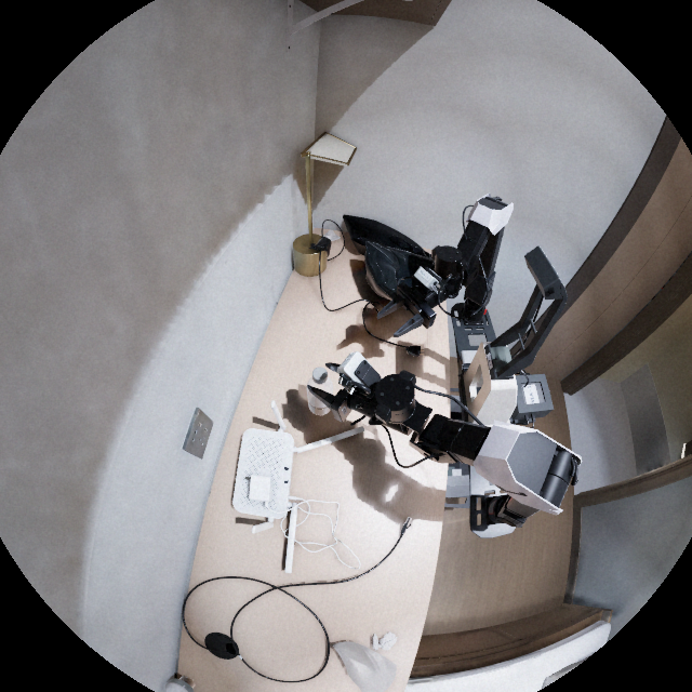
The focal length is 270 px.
- Find the depth of the white adapter located at <263, 483>.
- 49.5 centimetres or so.
- Judging from the image, how far is the brass desk lamp located at <309, 245> from the curved pale sheet located at <358, 653>?
- The distance is about 114.9 centimetres.
- What distance is the brass desk lamp located at <309, 245> from the camera at?
- Roughly 85.6 centimetres from the viewpoint.
- Quick check: how far is the white router located at <280, 447> from the white adapter located at <263, 483>?
- The distance is about 9.8 centimetres.
- Tell me the distance from the viewpoint to the white router located at <280, 447>.
- The white router located at <280, 447> sits about 57.0 centimetres away.
- The curved pale sheet located at <358, 653> is how far from the camera?
- The curved pale sheet located at <358, 653> sits about 31.8 centimetres away.
- Camera distance of the surface at <263, 134>?
- It's roughly 43.5 centimetres from the lens.
- How far are the surface at <288, 487> and the surface at <336, 61> from each other?
- Close to 118.2 centimetres.
